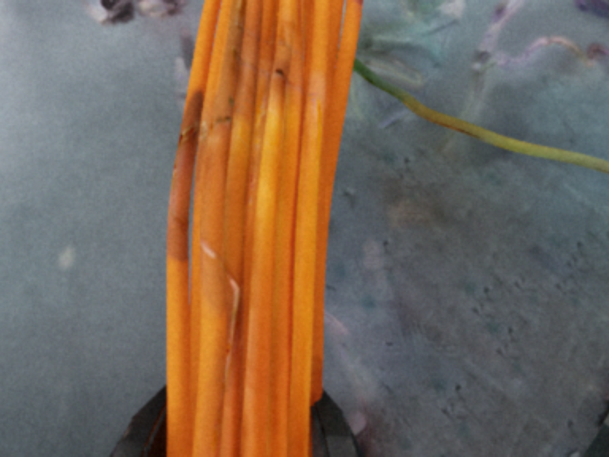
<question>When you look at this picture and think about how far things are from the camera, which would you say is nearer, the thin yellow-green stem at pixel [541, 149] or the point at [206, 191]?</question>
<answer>The point at [206, 191]</answer>
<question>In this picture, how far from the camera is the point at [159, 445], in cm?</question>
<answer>8.8cm</answer>
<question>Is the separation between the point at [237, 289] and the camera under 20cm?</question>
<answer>Yep</answer>
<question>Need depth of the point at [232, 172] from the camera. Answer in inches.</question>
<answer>4.5in</answer>
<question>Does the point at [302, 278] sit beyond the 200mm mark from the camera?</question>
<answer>Nope</answer>
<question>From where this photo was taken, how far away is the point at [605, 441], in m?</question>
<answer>0.325m</answer>
